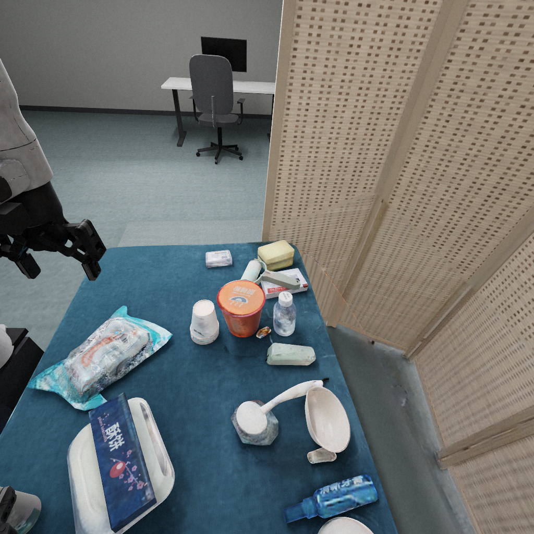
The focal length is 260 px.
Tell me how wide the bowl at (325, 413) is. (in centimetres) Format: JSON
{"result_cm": 8.4}
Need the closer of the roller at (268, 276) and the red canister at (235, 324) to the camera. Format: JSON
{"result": "red canister"}
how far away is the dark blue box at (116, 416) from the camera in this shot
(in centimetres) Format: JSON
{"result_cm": 44.7}
